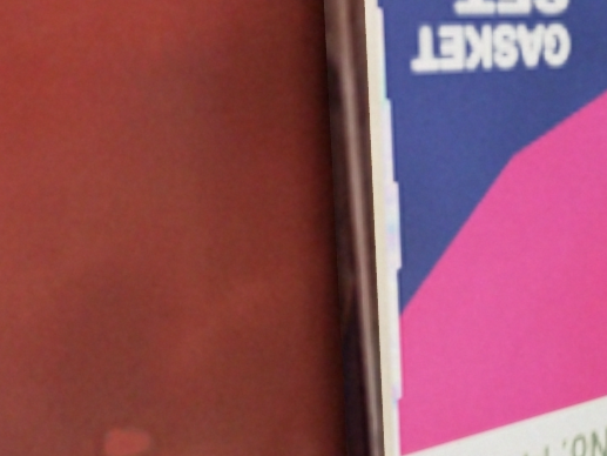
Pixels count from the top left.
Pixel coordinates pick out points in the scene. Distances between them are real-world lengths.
[request] distance the spot at pixel x=163, y=262 and the spot at pixel x=477, y=449
No need to be exact. Use a full sentence.
[reply] Going straight from the spot at pixel x=163, y=262 to the spot at pixel x=477, y=449 covers 4 in.
[request] How far from the camera would you say the spot at pixel x=477, y=449 is? No need to be exact. Use a full sentence.
[reply] From the lens, the spot at pixel x=477, y=449 is about 11 in away.
[request] How far from the spot at pixel x=177, y=417 is the spot at pixel x=288, y=240? No need to be exact. Use a full sentence.
[reply] Between the spot at pixel x=288, y=240 and the spot at pixel x=177, y=417, the distance is 2 in.
[request] What is the depth value of the spot at pixel x=288, y=240? No need to be exact. Use a full sentence.
[reply] Along the camera's viewing axis, the spot at pixel x=288, y=240 is 11 in out.
[request] camera to the spot at pixel x=177, y=417 distance pls
No need to be exact. Tell me briefly.
[reply] The depth of the spot at pixel x=177, y=417 is 10 in.
